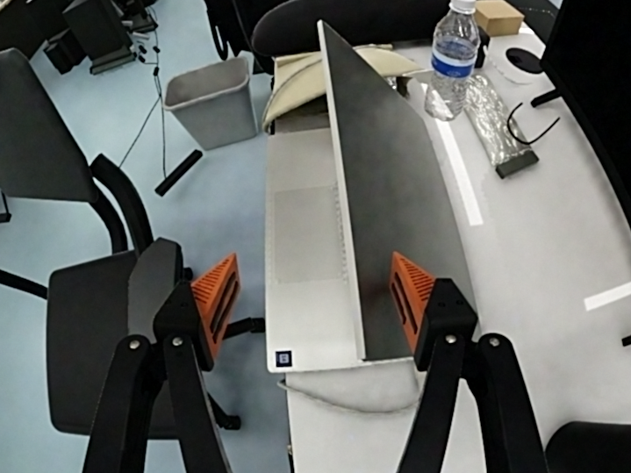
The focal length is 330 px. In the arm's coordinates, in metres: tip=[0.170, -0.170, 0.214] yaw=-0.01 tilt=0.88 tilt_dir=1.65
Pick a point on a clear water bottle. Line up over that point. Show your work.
Clear water bottle: pixel (455, 36)
Going straight down, the gripper lands at: (332, 313)
Error right in the picture ~ 0.167 m
Error up in the picture ~ 0.277 m
Picture right, in the arm's axes = (cos(yaw), sin(yaw)) = (cos(-0.01), sin(-0.01)) = (1.000, -0.010)
Picture up, in the arm's axes = (-sin(yaw), cos(yaw)) = (0.010, 1.000)
Move = error right * picture right + error up * picture up = 0.167 * (1.000, -0.010) + 0.277 * (0.010, 1.000) = (0.170, 0.275) m
New position = tip + move = (0.170, -0.170) + (0.170, 0.275) = (0.340, 0.105) m
Length of the move = sqrt(0.170**2 + 0.275**2) = 0.323 m
Lined up already (within 0.02 m)? 0.323 >= 0.02, so no
